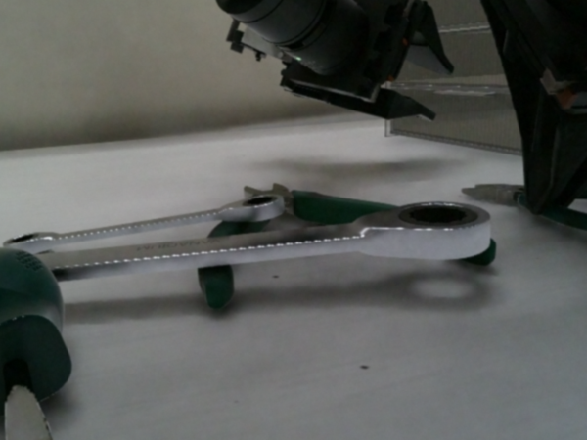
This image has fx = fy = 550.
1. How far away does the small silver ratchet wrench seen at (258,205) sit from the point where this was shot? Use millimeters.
252 mm
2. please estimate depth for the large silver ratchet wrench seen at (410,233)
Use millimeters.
201 mm
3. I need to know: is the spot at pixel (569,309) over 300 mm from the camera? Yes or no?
no
